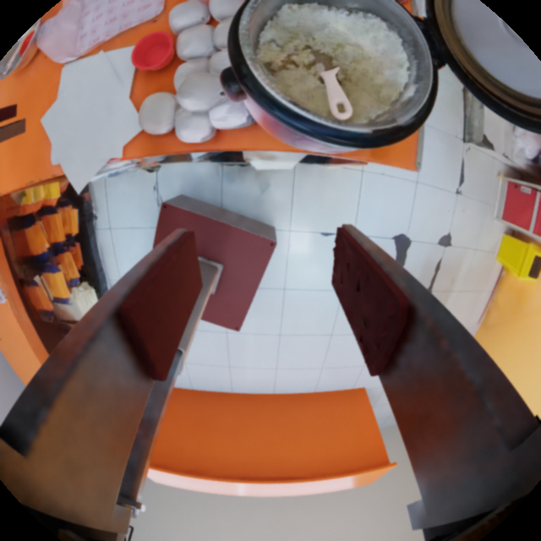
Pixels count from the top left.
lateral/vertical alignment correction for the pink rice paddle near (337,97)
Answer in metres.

right by 0.08 m / up by 0.11 m

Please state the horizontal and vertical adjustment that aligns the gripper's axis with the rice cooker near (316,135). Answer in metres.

right by 0.05 m / up by 0.06 m

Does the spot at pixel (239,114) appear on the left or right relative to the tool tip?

left

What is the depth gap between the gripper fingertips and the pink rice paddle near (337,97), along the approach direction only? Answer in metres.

0.20 m

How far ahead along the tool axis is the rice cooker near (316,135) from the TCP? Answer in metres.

0.19 m

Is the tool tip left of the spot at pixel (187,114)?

no

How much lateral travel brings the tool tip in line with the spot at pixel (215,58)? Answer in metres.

left by 0.09 m

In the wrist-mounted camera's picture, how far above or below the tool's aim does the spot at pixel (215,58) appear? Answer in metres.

up by 0.23 m

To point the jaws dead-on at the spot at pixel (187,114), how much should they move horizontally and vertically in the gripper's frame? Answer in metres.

left by 0.14 m / up by 0.12 m

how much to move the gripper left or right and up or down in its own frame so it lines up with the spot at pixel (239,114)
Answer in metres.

left by 0.04 m / up by 0.11 m

